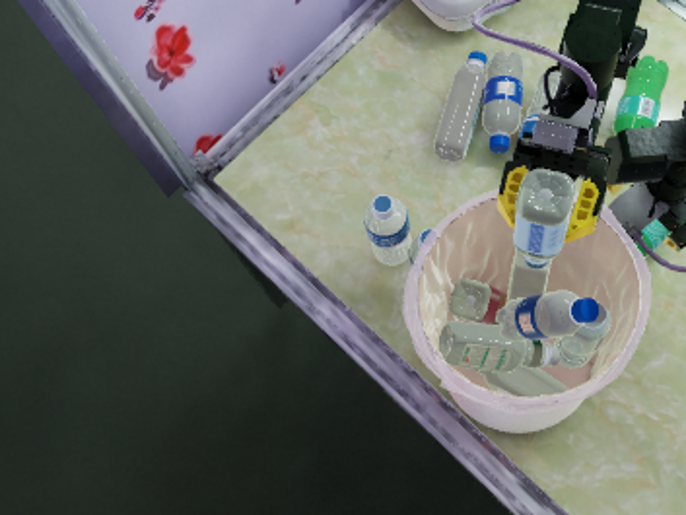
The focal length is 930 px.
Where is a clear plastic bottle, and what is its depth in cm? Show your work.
Pixel: (449, 142)
Edge pixels: (445, 161), (477, 60)
Apparent span = √((477 - 445)² + (161 - 60)²) = 106 px
Physical span ≈ 16.8 cm
Depth = focal length × physical span / apparent span = 930 × 16.8 / 106 = 147.4 cm
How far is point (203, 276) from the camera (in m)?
2.316
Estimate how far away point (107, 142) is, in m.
2.460
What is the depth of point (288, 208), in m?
1.487
